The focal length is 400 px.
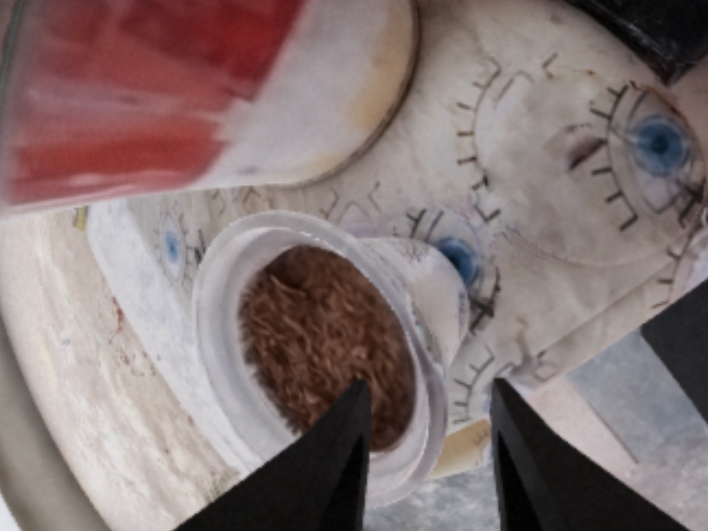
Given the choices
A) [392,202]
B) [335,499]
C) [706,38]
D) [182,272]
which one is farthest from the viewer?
[182,272]

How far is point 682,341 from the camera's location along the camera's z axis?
553mm

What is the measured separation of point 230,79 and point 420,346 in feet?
0.341

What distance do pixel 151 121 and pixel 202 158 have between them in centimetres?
3.5

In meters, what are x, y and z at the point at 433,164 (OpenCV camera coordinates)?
(0.040, -0.053, 0.201)

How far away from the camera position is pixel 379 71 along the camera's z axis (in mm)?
177

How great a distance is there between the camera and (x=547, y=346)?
0.607ft

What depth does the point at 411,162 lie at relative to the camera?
208 millimetres

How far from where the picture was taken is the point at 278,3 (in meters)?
0.114

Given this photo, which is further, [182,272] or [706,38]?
[182,272]

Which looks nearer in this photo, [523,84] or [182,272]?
[523,84]

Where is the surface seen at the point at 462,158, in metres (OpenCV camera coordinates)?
(0.053, -0.055, 0.193)

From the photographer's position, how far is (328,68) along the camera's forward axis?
0.495 ft

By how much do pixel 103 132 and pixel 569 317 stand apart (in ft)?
0.679

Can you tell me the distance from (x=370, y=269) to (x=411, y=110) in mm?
124

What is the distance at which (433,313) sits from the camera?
0.494ft

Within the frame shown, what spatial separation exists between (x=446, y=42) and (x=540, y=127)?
0.222ft

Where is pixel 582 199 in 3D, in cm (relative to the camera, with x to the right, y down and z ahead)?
(10.5, -3.3, 16.4)

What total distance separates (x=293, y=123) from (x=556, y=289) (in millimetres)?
144

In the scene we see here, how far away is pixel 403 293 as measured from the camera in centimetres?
11.1

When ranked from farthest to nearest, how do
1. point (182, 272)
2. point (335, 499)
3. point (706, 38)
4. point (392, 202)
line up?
point (182, 272)
point (392, 202)
point (706, 38)
point (335, 499)

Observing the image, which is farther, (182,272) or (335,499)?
(182,272)

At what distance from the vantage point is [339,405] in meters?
0.089
